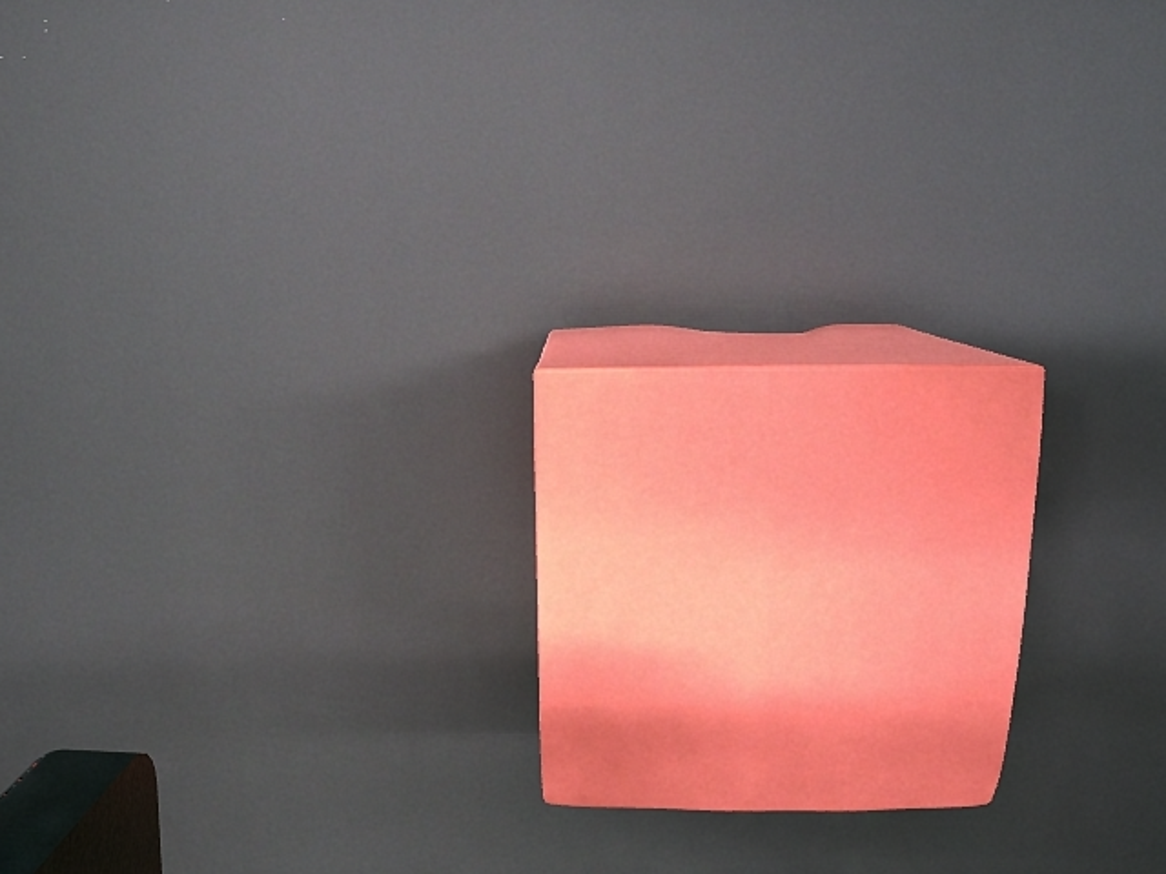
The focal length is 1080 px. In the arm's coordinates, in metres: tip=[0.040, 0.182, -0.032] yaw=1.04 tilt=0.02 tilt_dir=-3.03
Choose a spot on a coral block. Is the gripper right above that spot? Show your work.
Coral block: pixel (787, 518)
Where the gripper would land: (678, 602)
Offset right in the image ≈ 0.014 m
Offset up in the image ≈ 0.012 m
Image right, in the arm's axes = (cos(yaw), sin(yaw)) = (cos(1.04), sin(1.04)) = (0.506, 0.862)
Image up, in the arm's axes = (-sin(yaw), cos(yaw)) = (-0.862, 0.506)
Move = offset right × image right + offset up × image up = 0.014 × (0.506, 0.862) + 0.012 × (-0.862, 0.506) = (-0.003, 0.018) m
New position = tip + move = (0.040, 0.182) + (-0.003, 0.018) = (0.037, 0.200) m
Distance to move = √((-0.003)² + 0.018²) = 0.018 m
Lined up (within 0.02 m)? 0.018 < 0.02, so yes
